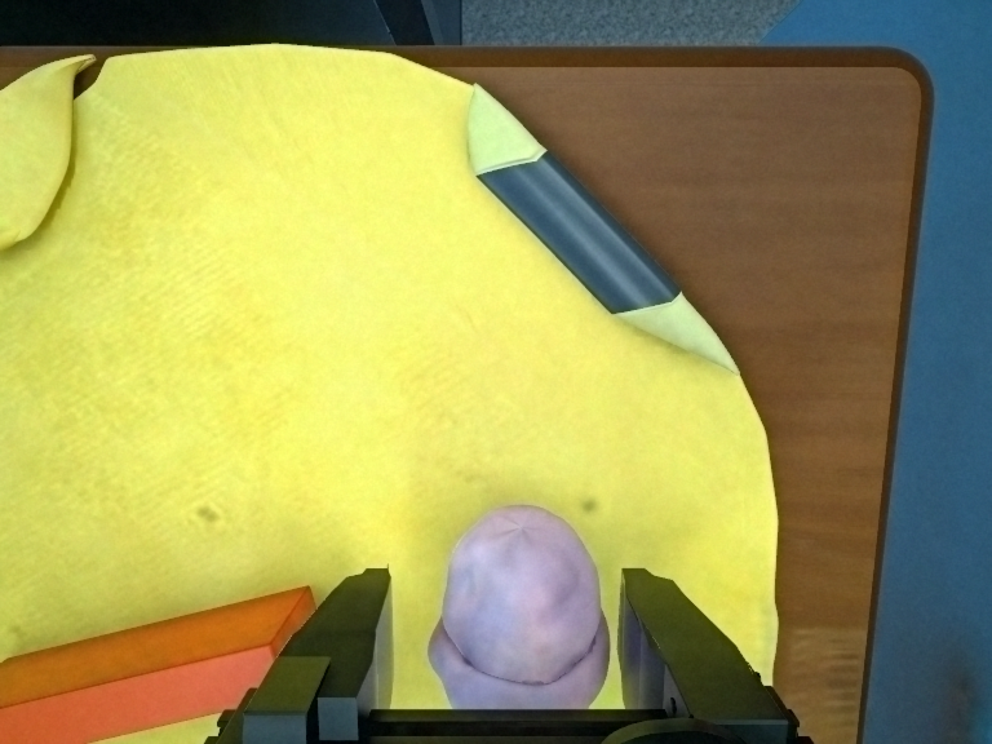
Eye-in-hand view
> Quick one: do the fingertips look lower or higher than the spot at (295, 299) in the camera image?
lower
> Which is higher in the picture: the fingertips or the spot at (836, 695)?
the fingertips
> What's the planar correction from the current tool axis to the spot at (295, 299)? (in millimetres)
53 millimeters to the left and 73 millimeters up
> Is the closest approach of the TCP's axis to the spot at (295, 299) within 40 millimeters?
no
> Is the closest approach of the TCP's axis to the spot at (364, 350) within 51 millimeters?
no
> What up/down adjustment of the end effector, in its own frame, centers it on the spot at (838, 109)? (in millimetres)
118 millimeters up
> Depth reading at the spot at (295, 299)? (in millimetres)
158 millimeters
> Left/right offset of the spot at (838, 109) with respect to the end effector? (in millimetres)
79 millimeters to the right
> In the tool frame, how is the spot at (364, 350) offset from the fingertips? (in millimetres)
36 millimeters to the left, 60 millimeters up and 21 millimeters forward
